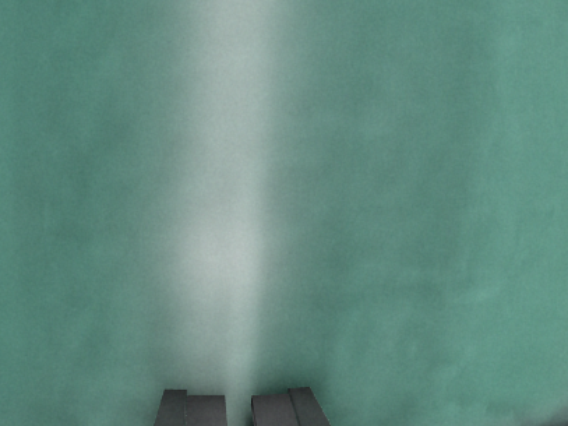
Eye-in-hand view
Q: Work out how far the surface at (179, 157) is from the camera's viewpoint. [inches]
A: 3.0 in
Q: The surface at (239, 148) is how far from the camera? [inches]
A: 3.0 in
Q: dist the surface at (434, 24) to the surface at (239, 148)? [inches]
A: 1.8 in
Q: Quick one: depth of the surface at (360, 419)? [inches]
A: 3.7 in
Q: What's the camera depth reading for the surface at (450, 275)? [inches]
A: 3.5 in
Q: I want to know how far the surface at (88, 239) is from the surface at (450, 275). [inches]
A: 2.8 in
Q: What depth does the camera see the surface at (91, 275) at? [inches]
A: 3.0 in
